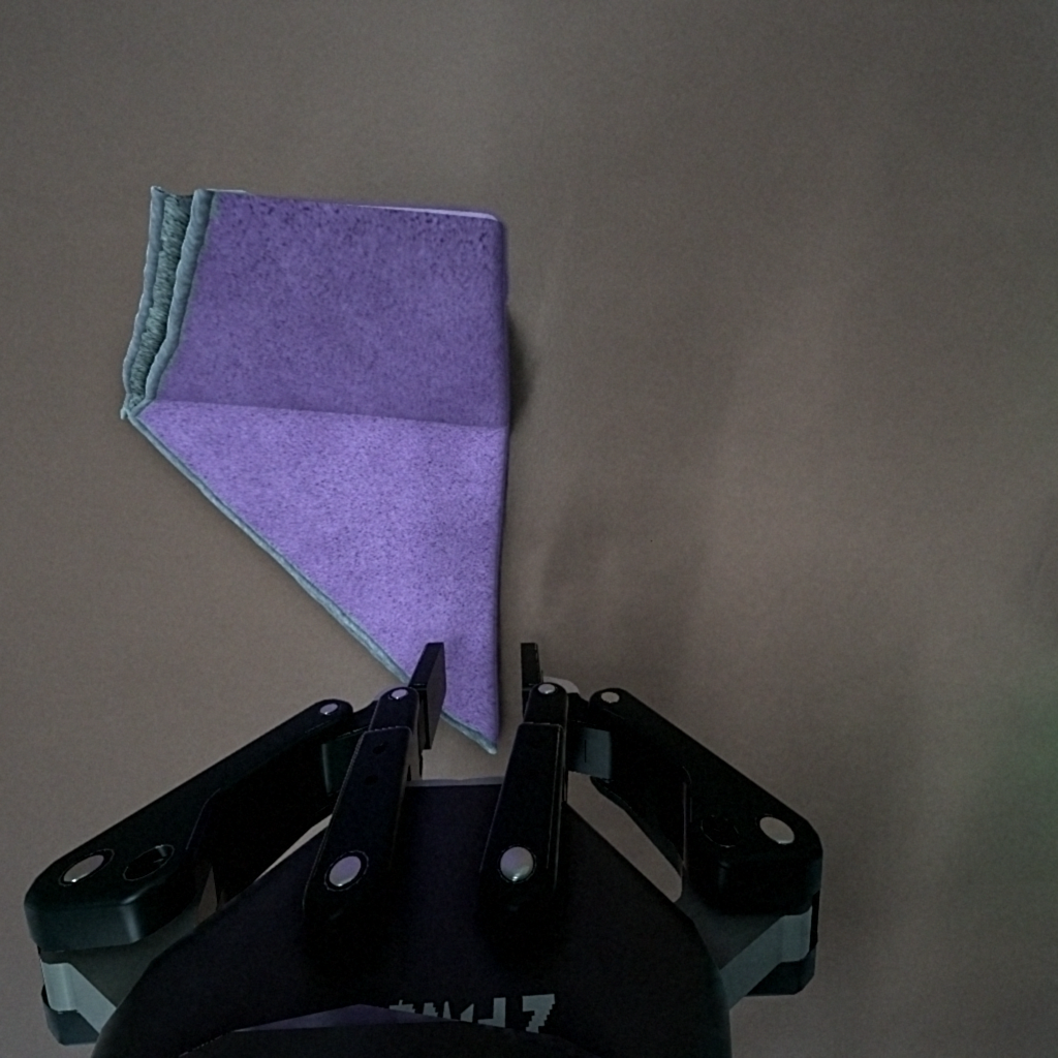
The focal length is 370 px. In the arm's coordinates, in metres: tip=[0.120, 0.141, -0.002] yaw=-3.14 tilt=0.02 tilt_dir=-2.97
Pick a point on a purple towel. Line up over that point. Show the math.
Purple towel: pixel (309, 422)
Spot straight below the gripper: (488, 653)
Gap right in the picture ≈ -0.075 m
Gap up in the picture ≈ 0.107 m
Picture right, in the arm's axes = (cos(yaw), sin(yaw)) = (cos(-3.14), sin(-3.14)) = (-1.000, -0.002)
Picture up, in the arm's axes = (-sin(yaw), cos(yaw)) = (0.002, -1.000)
Move = gap right · picture right + gap up · picture up = -0.075 · (-1.000, -0.002) + 0.107 · (0.002, -1.000) = (0.075, -0.107) m
New position = tip + move = (0.120, 0.141) + (0.075, -0.107) = (0.195, 0.034) m
Distance to move = √(0.075² + (-0.107)²) = 0.131 m
Lined up before moving (within 0.02 m)? 0.131 ≥ 0.02, so no
